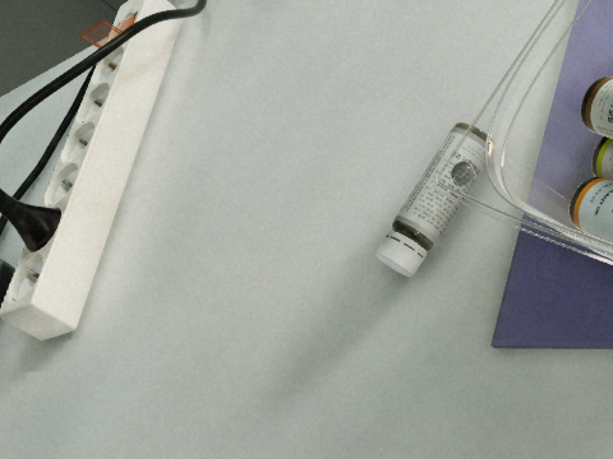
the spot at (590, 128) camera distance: 38.6 centimetres
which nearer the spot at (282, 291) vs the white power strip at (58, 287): the spot at (282, 291)
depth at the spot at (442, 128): 51.2 centimetres
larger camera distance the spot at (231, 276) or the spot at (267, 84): the spot at (267, 84)
